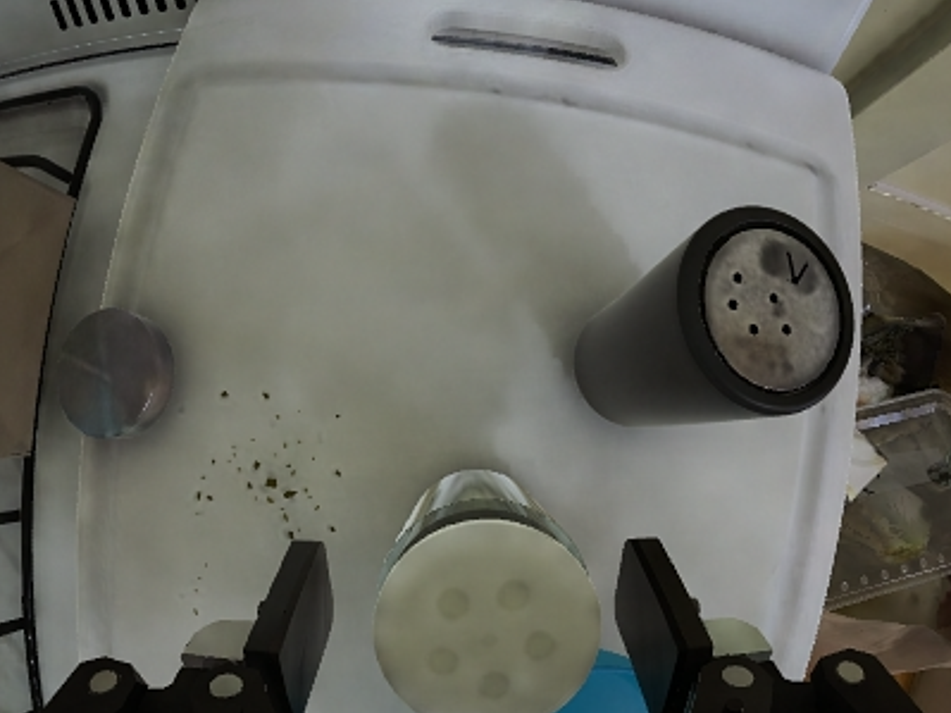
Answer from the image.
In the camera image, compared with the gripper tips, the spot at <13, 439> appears higher.
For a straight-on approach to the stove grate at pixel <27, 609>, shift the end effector 9 inches to the left and 4 inches down.
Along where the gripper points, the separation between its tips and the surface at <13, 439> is 2 inches.
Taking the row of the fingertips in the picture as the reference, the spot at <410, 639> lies below it.
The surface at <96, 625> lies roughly 6 inches from the fingertips.
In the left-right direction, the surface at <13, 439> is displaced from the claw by 7 inches to the left.
